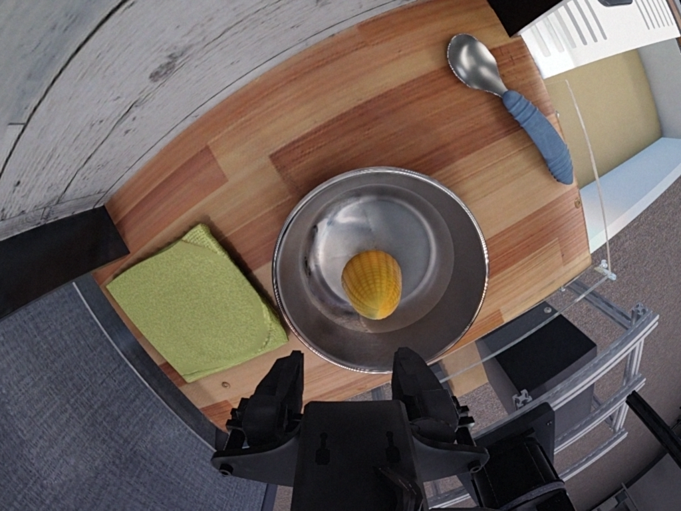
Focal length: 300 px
Operator: does the yellow corn at pixel (370, 287) sit closer to the lens than the green cloth at pixel (173, 299) does
A) Yes B) No
Robot: A)
Operator: does the blue handled spoon at pixel (464, 60) sit closer to the lens than pixel (396, 426) does
A) No B) Yes
Robot: A)
Operator: does pixel (253, 348) sit closer to the lens than pixel (343, 351) does
A) No B) Yes
Robot: A)
Operator: does pixel (289, 472) sit closer to the lens than the silver metal pot at pixel (439, 280) does
A) Yes B) No
Robot: A)
Operator: does pixel (419, 154) sit closer to the lens than pixel (487, 402) does
A) Yes B) No
Robot: A)
Operator: Guess how far pixel (538, 133) is from the lens.
A) 5.9 inches B) 3.8 inches C) 9.2 inches D) 14.3 inches
Robot: A)
